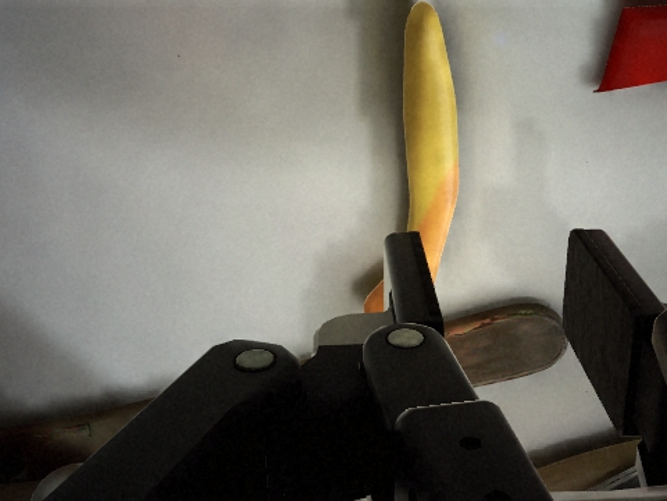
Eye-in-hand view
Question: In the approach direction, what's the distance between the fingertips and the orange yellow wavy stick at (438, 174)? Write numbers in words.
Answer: fifty-six millimetres

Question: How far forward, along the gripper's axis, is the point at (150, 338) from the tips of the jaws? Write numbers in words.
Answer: ninety-nine millimetres

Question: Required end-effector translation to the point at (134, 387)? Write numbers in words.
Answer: left by ninety-six millimetres, down by ninety millimetres, forward by one hundred eight millimetres

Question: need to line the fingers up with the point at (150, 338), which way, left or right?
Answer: left

